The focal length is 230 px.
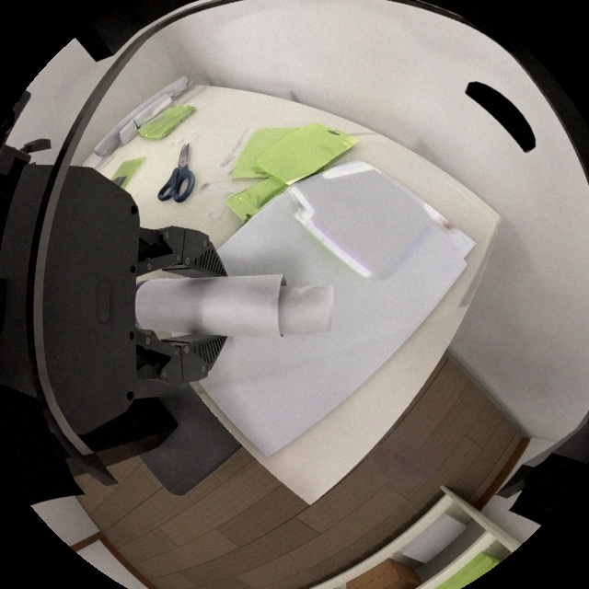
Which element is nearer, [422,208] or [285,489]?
[422,208]

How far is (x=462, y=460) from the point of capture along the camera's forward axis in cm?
76.9

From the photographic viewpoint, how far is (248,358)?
265 mm

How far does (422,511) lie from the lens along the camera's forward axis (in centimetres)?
70.7

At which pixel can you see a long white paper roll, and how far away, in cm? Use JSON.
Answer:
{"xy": [175, 86], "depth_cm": 51.4}

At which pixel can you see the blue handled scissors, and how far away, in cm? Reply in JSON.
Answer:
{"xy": [177, 182], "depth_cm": 36.9}

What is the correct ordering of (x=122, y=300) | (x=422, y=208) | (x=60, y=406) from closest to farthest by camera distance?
(x=60, y=406) < (x=122, y=300) < (x=422, y=208)

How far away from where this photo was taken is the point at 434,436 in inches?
33.21

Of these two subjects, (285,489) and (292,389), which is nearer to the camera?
(292,389)

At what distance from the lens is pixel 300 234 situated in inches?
11.61

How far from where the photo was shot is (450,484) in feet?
2.41

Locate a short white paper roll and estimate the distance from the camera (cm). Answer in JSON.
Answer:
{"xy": [248, 302], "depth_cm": 15.8}

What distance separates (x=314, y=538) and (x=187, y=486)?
29.45 inches

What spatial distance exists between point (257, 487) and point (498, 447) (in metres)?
1.34

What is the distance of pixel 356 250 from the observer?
285 mm

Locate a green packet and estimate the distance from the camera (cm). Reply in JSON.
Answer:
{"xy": [131, 168], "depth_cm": 42.1}

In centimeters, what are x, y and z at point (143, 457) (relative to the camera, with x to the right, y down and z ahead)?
(-63.6, 68.6, 66.1)

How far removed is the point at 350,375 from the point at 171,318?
7.65 inches

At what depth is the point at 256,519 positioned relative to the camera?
0.79m

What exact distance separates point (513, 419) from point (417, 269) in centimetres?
131.4

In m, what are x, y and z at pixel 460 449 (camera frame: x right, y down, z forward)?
(0.855, 0.798, 0.793)
